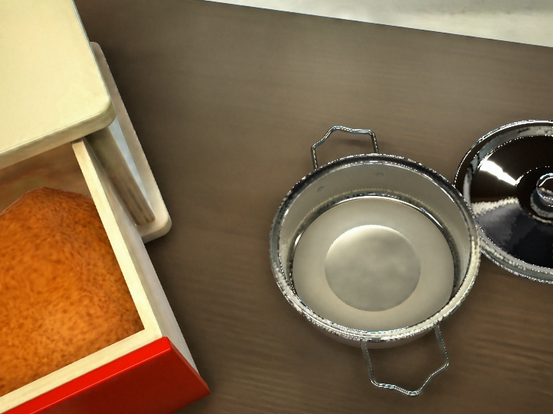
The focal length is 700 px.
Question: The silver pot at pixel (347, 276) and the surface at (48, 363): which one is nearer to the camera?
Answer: The surface at (48, 363).

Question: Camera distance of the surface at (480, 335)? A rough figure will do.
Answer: 33 centimeters.

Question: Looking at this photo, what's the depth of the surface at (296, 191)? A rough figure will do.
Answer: 35 centimeters.

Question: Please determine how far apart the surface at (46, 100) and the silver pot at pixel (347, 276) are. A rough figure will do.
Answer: 17 centimeters.

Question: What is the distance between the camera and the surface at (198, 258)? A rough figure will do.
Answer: 37 centimeters.

